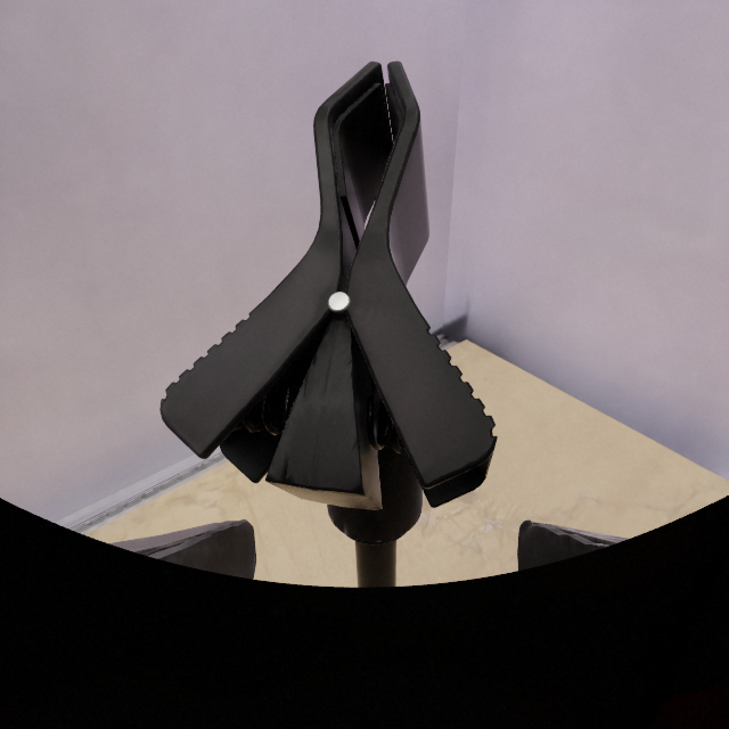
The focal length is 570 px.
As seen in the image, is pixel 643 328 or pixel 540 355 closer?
pixel 643 328

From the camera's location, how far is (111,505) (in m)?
0.484

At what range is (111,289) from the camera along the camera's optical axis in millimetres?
415

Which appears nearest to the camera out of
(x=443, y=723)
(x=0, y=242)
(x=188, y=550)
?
(x=443, y=723)

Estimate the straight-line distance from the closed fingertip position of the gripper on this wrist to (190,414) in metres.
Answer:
0.057

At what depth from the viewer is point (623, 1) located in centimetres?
41.4

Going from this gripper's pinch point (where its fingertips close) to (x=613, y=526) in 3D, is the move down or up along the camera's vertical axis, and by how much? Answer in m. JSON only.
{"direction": "down", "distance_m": 0.093}

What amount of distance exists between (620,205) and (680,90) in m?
0.093

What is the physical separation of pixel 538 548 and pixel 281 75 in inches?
16.35

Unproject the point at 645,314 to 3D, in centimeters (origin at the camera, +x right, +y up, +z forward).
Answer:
(24.7, 4.4, 49.7)

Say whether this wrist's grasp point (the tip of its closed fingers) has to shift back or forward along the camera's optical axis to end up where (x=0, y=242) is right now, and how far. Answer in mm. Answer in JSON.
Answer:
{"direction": "forward", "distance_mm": 231}

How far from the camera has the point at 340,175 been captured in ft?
0.321

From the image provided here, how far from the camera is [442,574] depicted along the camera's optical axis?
0.406 m

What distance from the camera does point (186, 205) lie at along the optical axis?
42.4cm

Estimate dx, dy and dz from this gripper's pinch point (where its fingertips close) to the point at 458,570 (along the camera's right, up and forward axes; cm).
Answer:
(6.3, -11.6, 28.3)

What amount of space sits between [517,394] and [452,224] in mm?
199

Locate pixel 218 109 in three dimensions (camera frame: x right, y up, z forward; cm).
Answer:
(-10.6, 18.4, 40.8)

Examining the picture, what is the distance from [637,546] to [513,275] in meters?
0.598

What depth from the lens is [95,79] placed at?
1.153ft

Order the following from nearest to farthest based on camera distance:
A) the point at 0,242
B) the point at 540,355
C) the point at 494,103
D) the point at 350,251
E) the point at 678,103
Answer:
the point at 350,251 → the point at 0,242 → the point at 678,103 → the point at 494,103 → the point at 540,355

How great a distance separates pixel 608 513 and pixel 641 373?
0.145 meters

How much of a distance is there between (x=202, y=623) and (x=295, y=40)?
478 millimetres

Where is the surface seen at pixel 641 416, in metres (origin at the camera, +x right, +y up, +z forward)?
(0.264, -0.049, 0.539)

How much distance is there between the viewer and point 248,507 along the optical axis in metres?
0.459

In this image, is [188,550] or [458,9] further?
[458,9]

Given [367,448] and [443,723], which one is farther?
[367,448]

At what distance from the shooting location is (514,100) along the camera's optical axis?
0.510 metres
